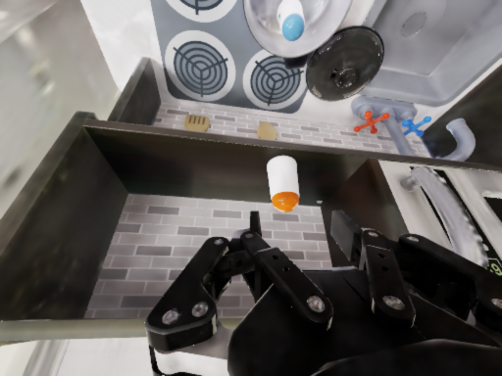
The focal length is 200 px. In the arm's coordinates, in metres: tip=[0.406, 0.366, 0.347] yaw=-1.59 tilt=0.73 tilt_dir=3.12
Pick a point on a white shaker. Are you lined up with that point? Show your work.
White shaker: pixel (281, 166)
Going straight down, the gripper lands at: (271, 49)
Gap right in the image: about -0.003 m
Gap up in the image: about -0.013 m
Image right, in the arm's axes = (cos(yaw), sin(yaw)) = (cos(-1.59), sin(-1.59)) = (-0.019, -1.000)
Image up, in the arm's axes = (-sin(yaw), cos(yaw)) = (1.000, -0.019)
Move = gap right * image right + gap up * image up = -0.003 * (-0.019, -1.000) + (-0.013) * (1.000, -0.019) = (-0.013, 0.003) m
Target = tip + move = (0.406, 0.366) + (-0.013, 0.003) = (0.393, 0.369) m
Distance to move = sqrt((-0.013)^2 + 0.003^2) = 0.013 m
Lined up (within 0.02 m)? 0.013 < 0.02, so yes
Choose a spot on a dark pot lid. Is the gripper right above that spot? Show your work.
Dark pot lid: pixel (352, 65)
Going straight down, the gripper lands at: (271, 49)
Gap right in the image: about 0.127 m
Gap up in the image: about -0.016 m
Image right, in the arm's axes = (cos(yaw), sin(yaw)) = (cos(-1.59), sin(-1.59)) = (-0.019, -1.000)
Image up, in the arm's axes = (-sin(yaw), cos(yaw)) = (1.000, -0.019)
Move = gap right * image right + gap up * image up = 0.127 * (-0.019, -1.000) + (-0.016) * (1.000, -0.019) = (-0.018, -0.127) m
Target = tip + move = (0.406, 0.366) + (-0.018, -0.127) = (0.388, 0.239) m
Distance to move = sqrt((-0.018)^2 + (-0.127)^2) = 0.128 m
Lined up (within 0.02 m)? 0.128 >= 0.02, so no
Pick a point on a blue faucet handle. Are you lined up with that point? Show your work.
Blue faucet handle: pixel (419, 132)
Going straight down, the gripper lands at: (271, 49)
Gap right in the image: about 0.289 m
Gap up in the image: about -0.126 m
Image right, in the arm's axes = (cos(yaw), sin(yaw)) = (cos(-1.59), sin(-1.59)) = (-0.019, -1.000)
Image up, in the arm's axes = (-sin(yaw), cos(yaw)) = (1.000, -0.019)
Move = gap right * image right + gap up * image up = 0.289 * (-0.019, -1.000) + (-0.126) * (1.000, -0.019) = (-0.131, -0.287) m
Target = tip + move = (0.406, 0.366) + (-0.131, -0.287) = (0.275, 0.079) m
Distance to move = sqrt((-0.131)^2 + (-0.287)^2) = 0.315 m
Lined up (within 0.02 m)? 0.315 >= 0.02, so no
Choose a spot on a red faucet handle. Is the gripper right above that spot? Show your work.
Red faucet handle: pixel (370, 121)
Going straight down, the gripper lands at: (271, 49)
Gap right in the image: about 0.183 m
Gap up in the image: about -0.099 m
Image right, in the arm's axes = (cos(yaw), sin(yaw)) = (cos(-1.59), sin(-1.59)) = (-0.019, -1.000)
Image up, in the arm's axes = (-sin(yaw), cos(yaw)) = (1.000, -0.019)
Move = gap right * image right + gap up * image up = 0.183 * (-0.019, -1.000) + (-0.099) * (1.000, -0.019) = (-0.102, -0.181) m
Target = tip + move = (0.406, 0.366) + (-0.102, -0.181) = (0.304, 0.185) m
Distance to move = sqrt((-0.102)^2 + (-0.181)^2) = 0.208 m
Lined up (within 0.02 m)? 0.208 >= 0.02, so no
